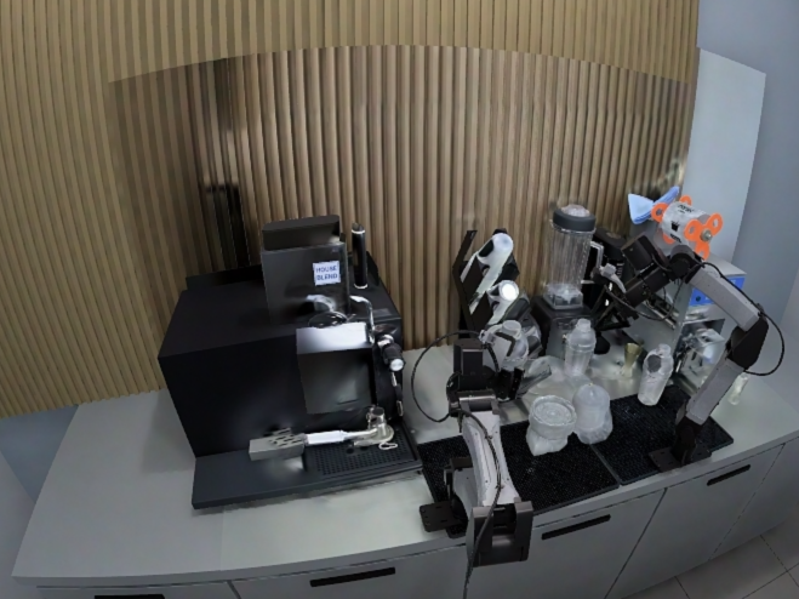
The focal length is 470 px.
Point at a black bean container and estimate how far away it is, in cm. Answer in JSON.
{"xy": [313, 280], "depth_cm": 98.9}
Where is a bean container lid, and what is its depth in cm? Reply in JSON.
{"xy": [329, 232], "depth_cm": 94.4}
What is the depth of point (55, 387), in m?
1.225
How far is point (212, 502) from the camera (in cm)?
98.0
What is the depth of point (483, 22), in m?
1.057
